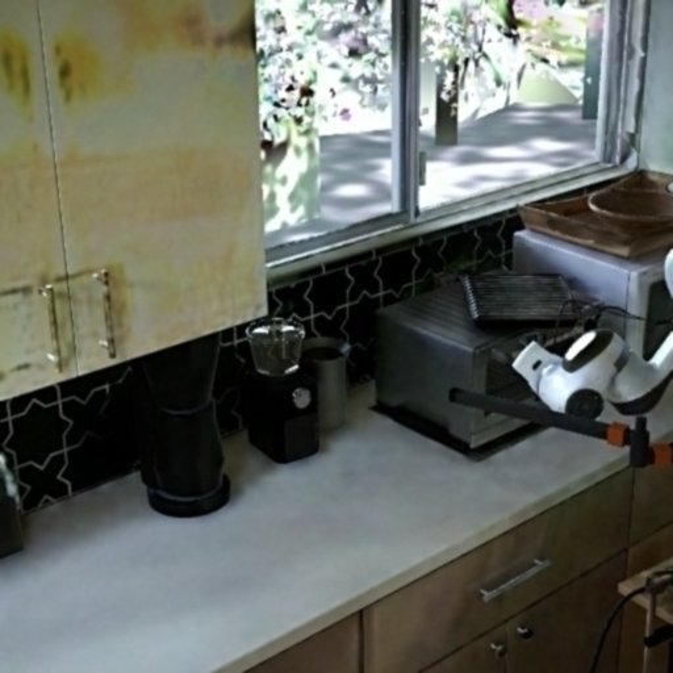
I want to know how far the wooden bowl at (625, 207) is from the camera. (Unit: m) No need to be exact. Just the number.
3.1
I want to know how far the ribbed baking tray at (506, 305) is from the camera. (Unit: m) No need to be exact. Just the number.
2.7
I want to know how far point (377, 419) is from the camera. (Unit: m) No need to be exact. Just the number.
2.8
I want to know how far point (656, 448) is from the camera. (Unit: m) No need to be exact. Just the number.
1.8
